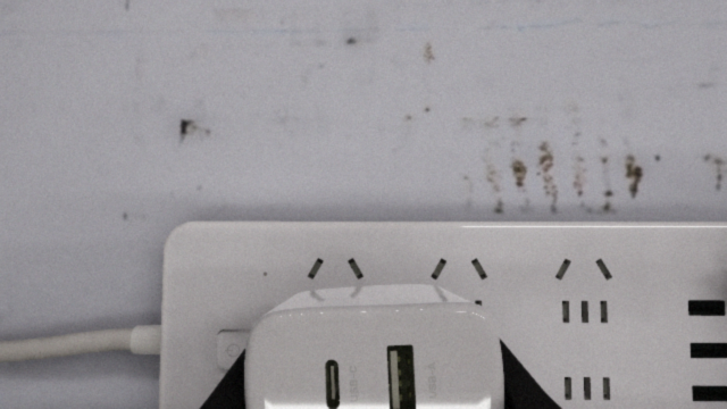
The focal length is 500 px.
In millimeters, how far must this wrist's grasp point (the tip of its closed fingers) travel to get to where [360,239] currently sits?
48

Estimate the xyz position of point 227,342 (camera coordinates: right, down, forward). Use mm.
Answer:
(-45, 46, 167)

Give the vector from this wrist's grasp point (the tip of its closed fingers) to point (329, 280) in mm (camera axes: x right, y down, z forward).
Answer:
(-13, -8, 42)

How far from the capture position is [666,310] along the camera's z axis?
16.9 cm

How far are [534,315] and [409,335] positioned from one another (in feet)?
0.302

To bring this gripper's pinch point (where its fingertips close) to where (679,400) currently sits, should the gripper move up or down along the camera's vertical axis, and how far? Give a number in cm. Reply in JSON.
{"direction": "down", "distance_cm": 3.1}

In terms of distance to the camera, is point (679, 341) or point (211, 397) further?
point (679, 341)

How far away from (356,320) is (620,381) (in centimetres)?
12.0

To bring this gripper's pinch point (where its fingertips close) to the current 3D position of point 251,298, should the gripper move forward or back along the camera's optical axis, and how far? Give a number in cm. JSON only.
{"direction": "forward", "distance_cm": 4.2}

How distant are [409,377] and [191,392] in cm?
9.9

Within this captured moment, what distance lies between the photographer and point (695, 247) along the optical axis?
17.0cm

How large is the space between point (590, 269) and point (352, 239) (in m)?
0.081

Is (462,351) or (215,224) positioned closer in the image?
(462,351)

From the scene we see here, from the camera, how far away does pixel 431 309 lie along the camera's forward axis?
0.093 m

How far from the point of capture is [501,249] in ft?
0.560

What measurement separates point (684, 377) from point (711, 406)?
0.012 meters

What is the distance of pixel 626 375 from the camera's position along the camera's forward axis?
0.548ft

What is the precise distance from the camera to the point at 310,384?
0.300ft

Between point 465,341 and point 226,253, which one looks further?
point 226,253

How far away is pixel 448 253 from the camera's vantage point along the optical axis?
17.1 cm

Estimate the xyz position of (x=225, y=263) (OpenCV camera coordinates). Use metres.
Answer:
(-0.047, 0.020, 0.172)

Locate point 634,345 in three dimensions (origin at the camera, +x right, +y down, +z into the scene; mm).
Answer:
(91, 47, 168)

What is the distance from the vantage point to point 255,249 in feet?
0.564

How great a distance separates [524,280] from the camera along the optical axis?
0.170 metres
